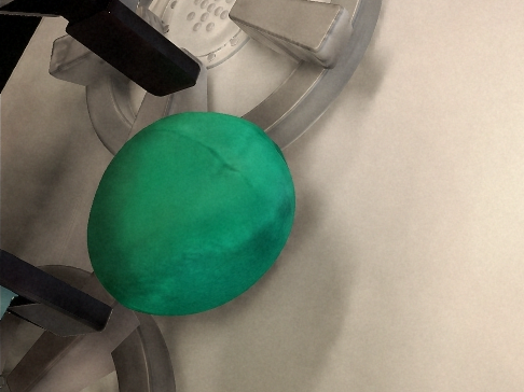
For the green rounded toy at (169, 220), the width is 60 mm.
